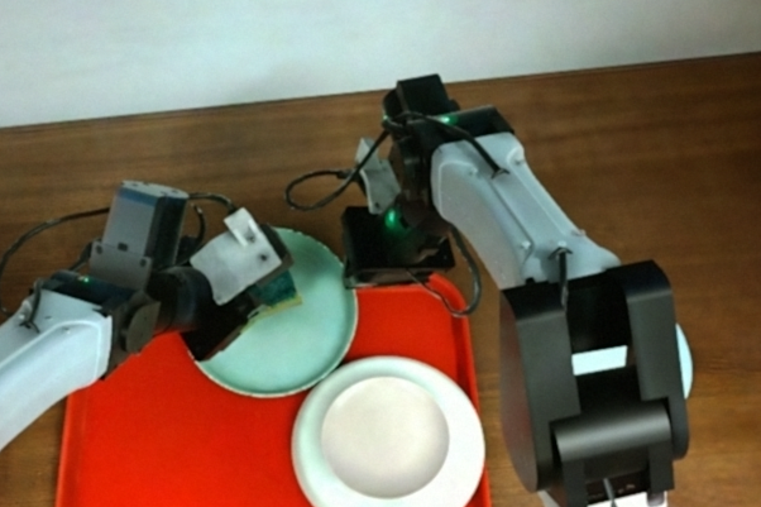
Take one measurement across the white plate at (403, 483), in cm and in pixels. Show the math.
True span ≈ 18.1 cm
Edge pixels: (292, 448), (484, 448)
Apparent span = 484 − 292 = 192 px
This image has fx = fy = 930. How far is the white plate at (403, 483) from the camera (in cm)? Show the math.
Depth = focal length × true span / apparent span = 930 × 18.1 / 192 = 87.7 cm
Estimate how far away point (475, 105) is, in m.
1.13
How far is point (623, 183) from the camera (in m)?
1.06
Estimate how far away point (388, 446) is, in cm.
88.2
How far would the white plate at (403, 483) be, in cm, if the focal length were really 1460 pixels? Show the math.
Depth = focal length × true span / apparent span = 1460 × 18.1 / 192 = 137.6 cm
